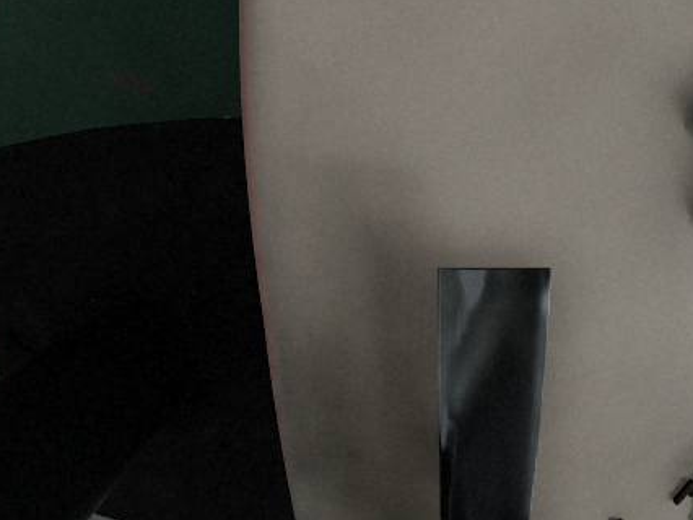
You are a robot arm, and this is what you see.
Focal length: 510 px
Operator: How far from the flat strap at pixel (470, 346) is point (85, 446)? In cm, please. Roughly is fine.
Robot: 43 centimeters.
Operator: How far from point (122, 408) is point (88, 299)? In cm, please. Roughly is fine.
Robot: 18 centimeters.
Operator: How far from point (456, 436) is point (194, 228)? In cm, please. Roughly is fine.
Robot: 47 centimeters.
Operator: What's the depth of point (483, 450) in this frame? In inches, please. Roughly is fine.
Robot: 4 inches.
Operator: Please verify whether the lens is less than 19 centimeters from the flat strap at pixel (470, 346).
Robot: Yes.
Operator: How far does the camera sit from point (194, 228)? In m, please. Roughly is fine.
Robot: 0.53 meters.
